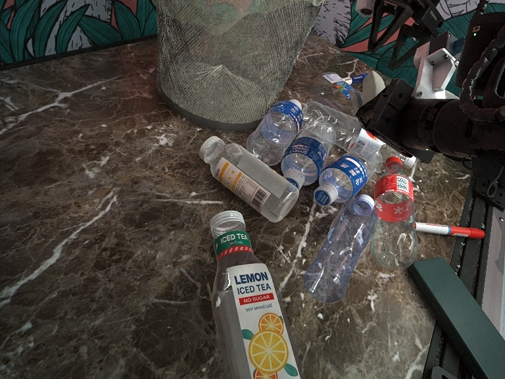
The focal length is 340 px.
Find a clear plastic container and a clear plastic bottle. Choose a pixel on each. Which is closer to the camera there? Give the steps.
Clear plastic container: at (236, 284), depth ≈ 32.1 cm
Clear plastic bottle: at (266, 186), depth ≈ 43.8 cm
Comparison: 32.1 < 43.8
Closer to the camera: clear plastic container
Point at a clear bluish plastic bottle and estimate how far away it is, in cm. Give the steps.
Position in the image: (361, 222)
Edges: (324, 242), (359, 257)
Size in the image = √((359 - 324)² + (257 - 242)²) = 38 px
Physical size ≈ 4.8 cm
Depth = focal length × physical size / size in the image = 340 × 4.8 / 38 = 42.9 cm
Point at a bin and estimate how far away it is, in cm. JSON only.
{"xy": [313, 12], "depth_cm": 47.9}
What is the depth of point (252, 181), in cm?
44.1
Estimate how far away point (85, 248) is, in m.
0.361
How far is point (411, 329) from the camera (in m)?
0.426
